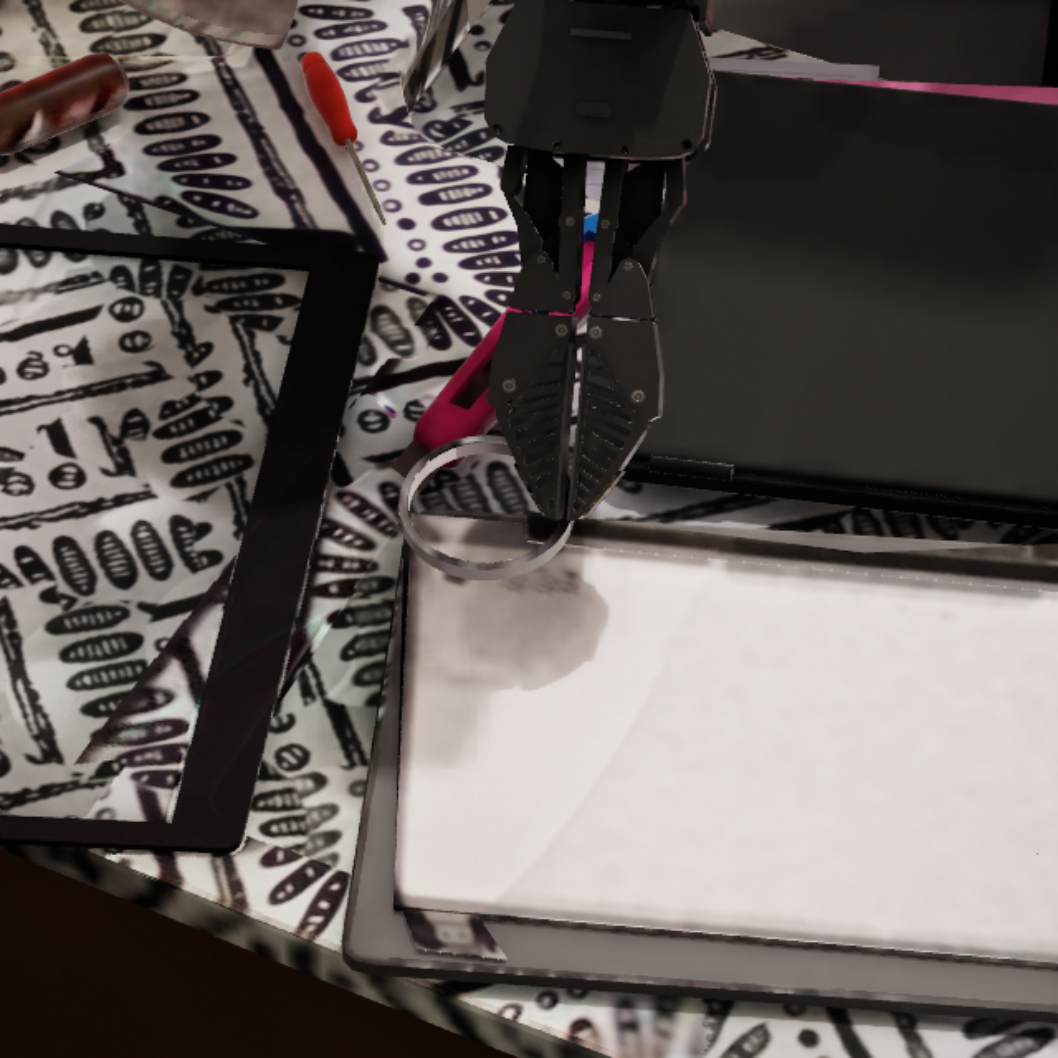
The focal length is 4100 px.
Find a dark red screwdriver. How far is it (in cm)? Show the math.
Location: (25, 119)
Edges: (45, 72), (70, 130)
Apparent span = √((70 - 45)² + (130 - 72)²) = 63 px
Physical span ≈ 2.6 cm
Depth = focal length × physical span / apparent span = 4100 × 2.6 / 63 = 169.2 cm
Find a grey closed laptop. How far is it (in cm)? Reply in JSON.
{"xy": [931, 979], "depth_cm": 143.3}
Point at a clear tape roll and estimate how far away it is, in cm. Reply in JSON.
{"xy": [462, 567], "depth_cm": 149.8}
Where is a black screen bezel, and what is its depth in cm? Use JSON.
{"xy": [235, 681], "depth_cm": 153.8}
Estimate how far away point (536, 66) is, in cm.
147.5
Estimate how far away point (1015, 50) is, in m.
2.28
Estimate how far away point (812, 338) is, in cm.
163.2
